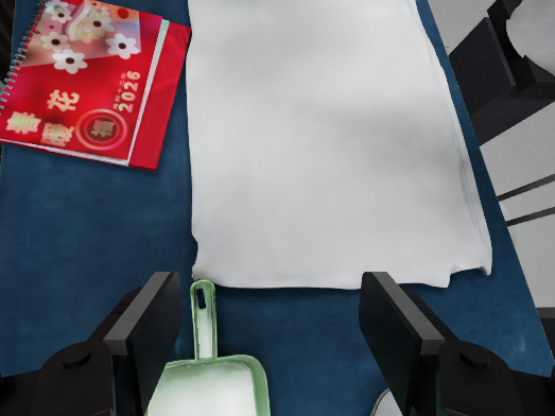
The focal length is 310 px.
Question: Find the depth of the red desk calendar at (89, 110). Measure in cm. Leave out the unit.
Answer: 34.0

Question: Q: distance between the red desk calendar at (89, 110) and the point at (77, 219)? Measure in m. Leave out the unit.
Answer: 0.122

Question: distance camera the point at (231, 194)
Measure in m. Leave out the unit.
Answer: 0.345

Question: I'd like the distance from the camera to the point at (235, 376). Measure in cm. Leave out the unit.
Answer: 29.8

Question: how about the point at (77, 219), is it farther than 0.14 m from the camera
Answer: Yes.

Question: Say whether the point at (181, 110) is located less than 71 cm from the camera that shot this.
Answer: Yes.

